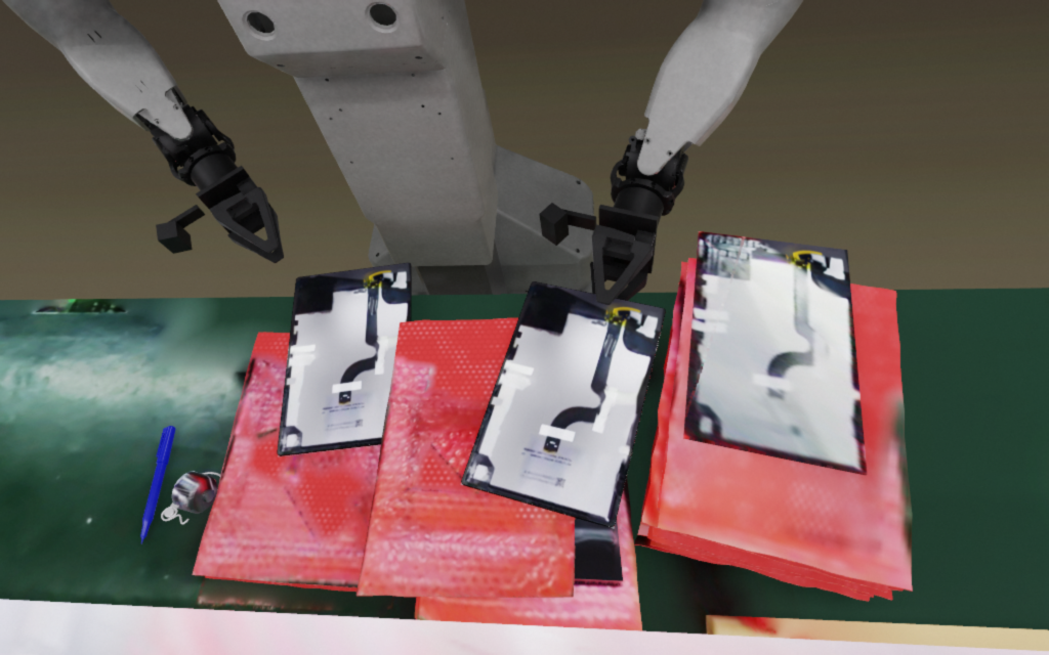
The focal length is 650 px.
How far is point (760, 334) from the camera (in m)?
0.65
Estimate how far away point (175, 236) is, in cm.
81.5
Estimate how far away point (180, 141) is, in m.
0.85
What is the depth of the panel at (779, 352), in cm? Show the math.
Real size ≈ 15.6 cm
Opposite edges: (690, 346), (857, 358)
Size in the image = sqrt((857 - 690)^2 + (358 - 346)^2) = 167 px
Depth = focal length * real size / size in the image = 650 * 15.6 / 167 = 60.7 cm
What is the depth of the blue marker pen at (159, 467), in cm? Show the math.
Real size ≈ 13.1 cm
Opposite edges: (144, 538), (169, 425)
Size in the image = sqrt((169 - 144)^2 + (538 - 425)^2) = 116 px
Depth = focal length * real size / size in the image = 650 * 13.1 / 116 = 73.4 cm
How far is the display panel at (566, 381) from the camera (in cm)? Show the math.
Real size ≈ 23.9 cm
Opposite edges: (537, 506), (588, 292)
Size in the image = sqrt((588 - 537)^2 + (506 - 292)^2) = 220 px
Depth = focal length * real size / size in the image = 650 * 23.9 / 220 = 70.6 cm
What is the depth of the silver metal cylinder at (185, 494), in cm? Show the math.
Real size ≈ 4.5 cm
Opposite edges: (173, 488), (209, 505)
Size in the image = sqrt((209 - 173)^2 + (505 - 488)^2) = 40 px
Depth = focal length * real size / size in the image = 650 * 4.5 / 40 = 73.1 cm
